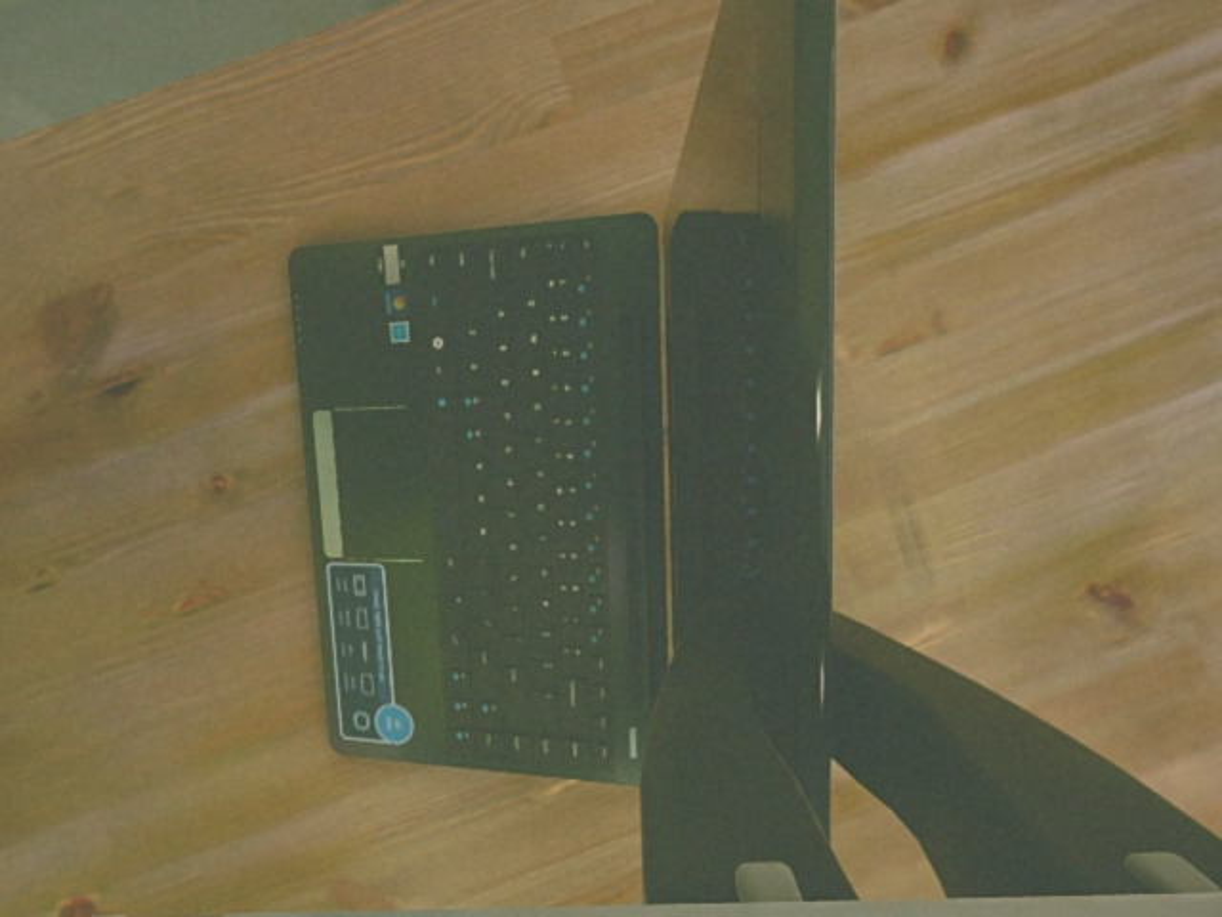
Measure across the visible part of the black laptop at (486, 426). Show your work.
Actual size ≈ 29.2 cm
Edge pixels: (471, 229), (513, 773)
Size in the image = √((513 - 471)² + (773 - 229)²) = 546 px
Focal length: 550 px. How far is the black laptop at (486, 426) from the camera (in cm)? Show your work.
Depth = focal length × actual size / size in the image = 550 × 29.2 / 546 = 29.4 cm
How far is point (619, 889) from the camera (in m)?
0.358
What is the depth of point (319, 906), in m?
0.347
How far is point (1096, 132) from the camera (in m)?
0.329
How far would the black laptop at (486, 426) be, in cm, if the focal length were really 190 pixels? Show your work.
Depth = focal length × actual size / size in the image = 190 × 29.2 / 546 = 10.2 cm
